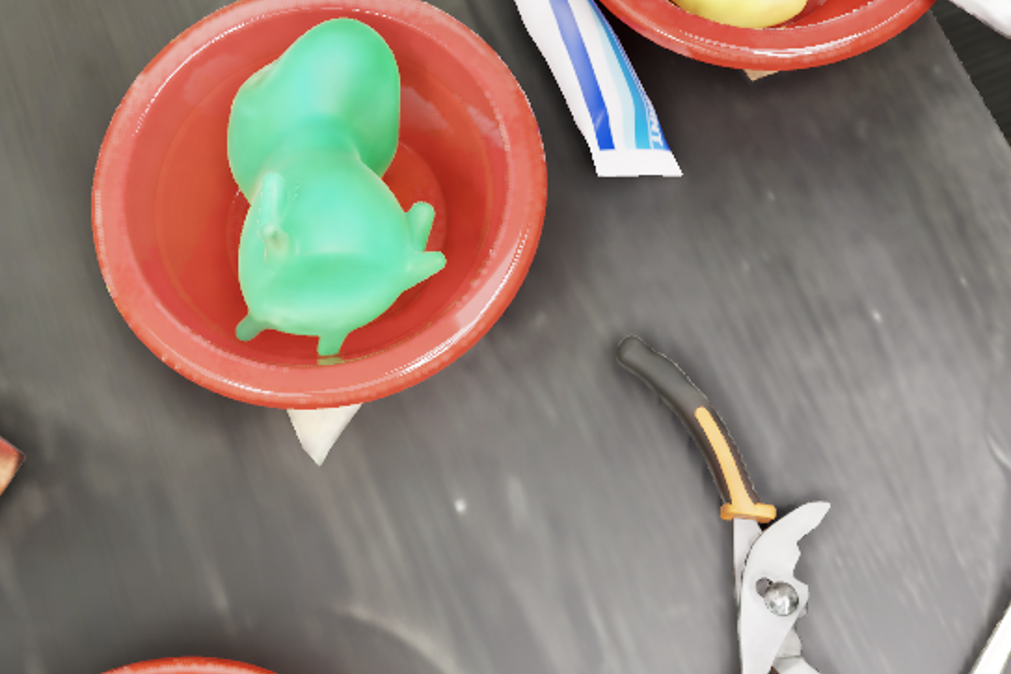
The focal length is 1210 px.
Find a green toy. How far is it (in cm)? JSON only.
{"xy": [345, 257], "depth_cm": 41.5}
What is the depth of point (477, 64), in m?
0.475
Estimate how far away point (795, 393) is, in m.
0.486
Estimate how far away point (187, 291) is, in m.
0.475
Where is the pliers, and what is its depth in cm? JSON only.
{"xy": [769, 568], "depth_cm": 45.4}
